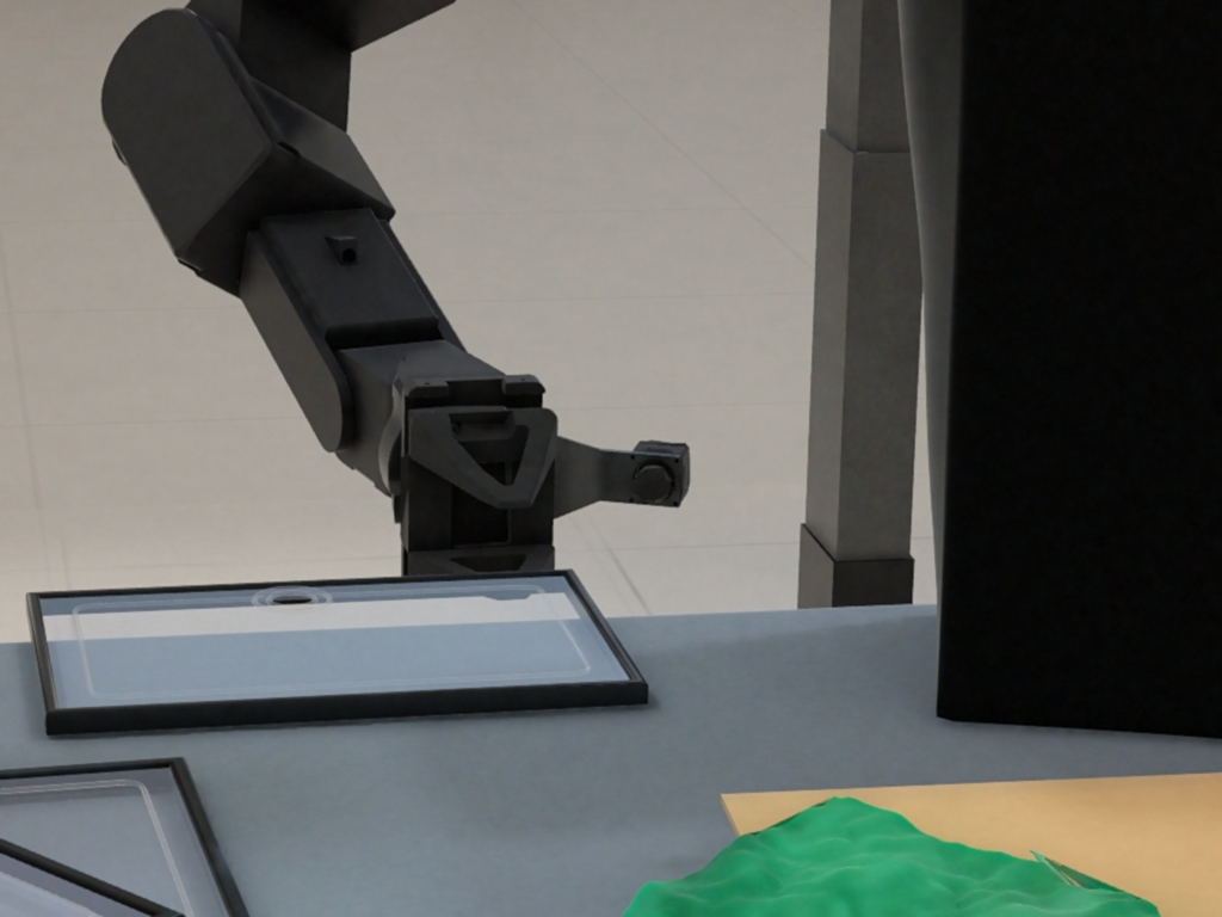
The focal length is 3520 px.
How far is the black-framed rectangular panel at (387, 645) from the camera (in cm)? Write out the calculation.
Real size ≈ 23.7 cm
Edge pixels: (34, 664), (615, 634)
Size in the image = √((615 − 34)² + (664 − 634)²) = 582 px
Depth = focal length × real size / size in the image = 3520 × 23.7 / 582 = 143.3 cm
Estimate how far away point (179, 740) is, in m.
1.346
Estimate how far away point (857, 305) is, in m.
2.041
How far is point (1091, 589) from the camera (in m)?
1.369
